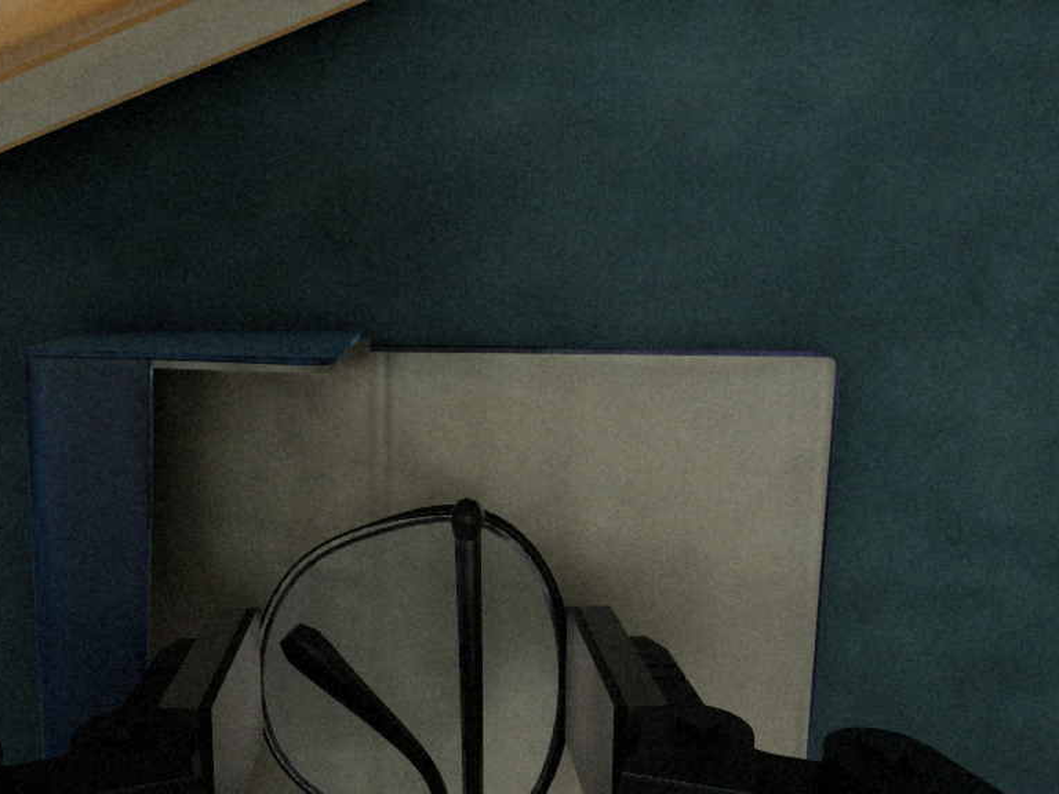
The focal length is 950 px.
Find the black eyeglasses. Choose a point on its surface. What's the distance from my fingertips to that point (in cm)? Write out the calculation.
Where the fingertips would meet: pixel (413, 675), depth ~ 14.8 cm
Black eyeglasses: pixel (488, 696), depth ~ 15.2 cm
Ahead = object depth - fingertip depth = 15.2 - 14.8 = 0.4 cm
Right of the fingertips ~ 1.2 cm
Down from the fingertips ~ 0.5 cm
Distance = sqrt(ahead**2 + right**2 + down**2) = sqrt(0.4**2 + 1.2**2 + 0.5**2) = 1.4 cm
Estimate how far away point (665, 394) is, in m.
0.176
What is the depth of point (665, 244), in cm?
17.4
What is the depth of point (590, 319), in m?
0.177
